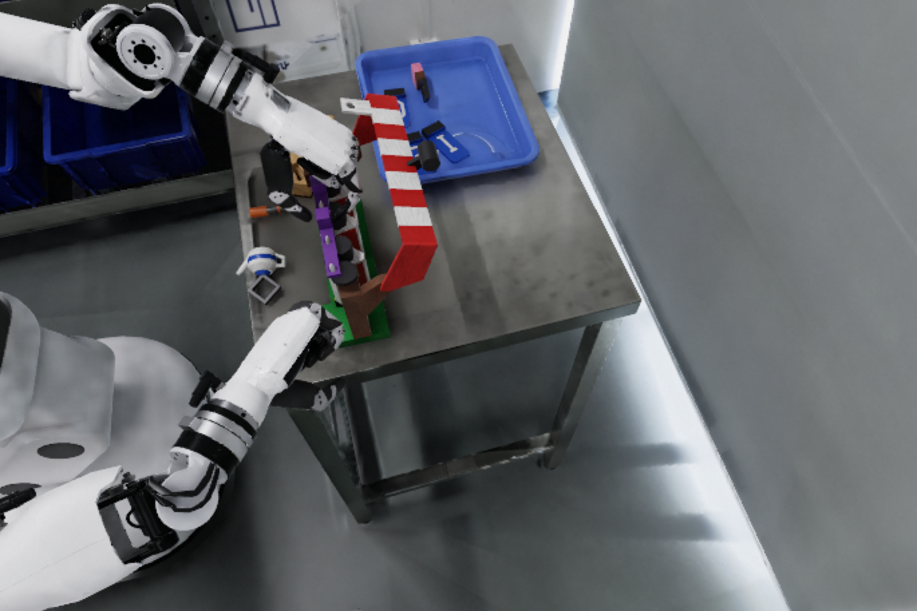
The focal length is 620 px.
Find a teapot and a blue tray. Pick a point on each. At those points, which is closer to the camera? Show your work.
Teapot: pixel (268, 261), depth: about 85.8 cm
Blue tray: pixel (463, 92), depth: about 109.2 cm
Compare the depths: 85.8 < 109.2
Answer: teapot
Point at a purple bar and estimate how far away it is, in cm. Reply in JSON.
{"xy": [323, 218], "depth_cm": 73.7}
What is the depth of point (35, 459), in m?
1.08
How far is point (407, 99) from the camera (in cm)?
108.0
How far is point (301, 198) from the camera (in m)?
0.96
